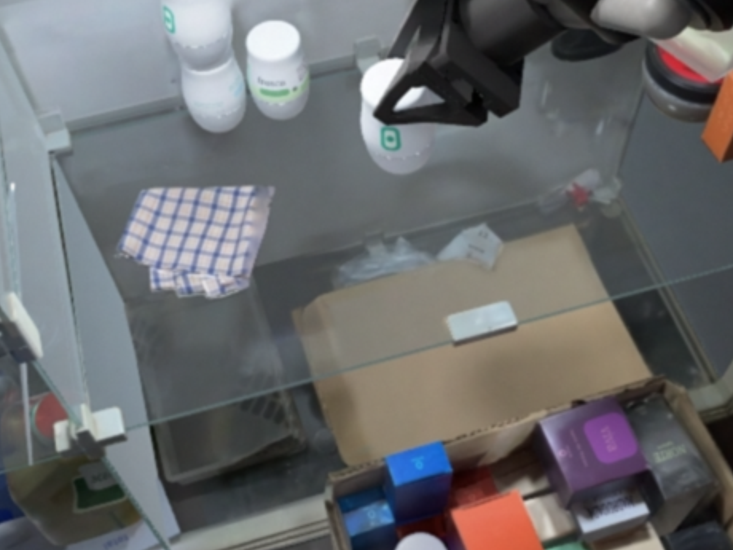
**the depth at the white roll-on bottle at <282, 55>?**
Roughly 32.0 inches.

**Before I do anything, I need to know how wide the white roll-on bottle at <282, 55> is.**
Around 2.0 inches across.

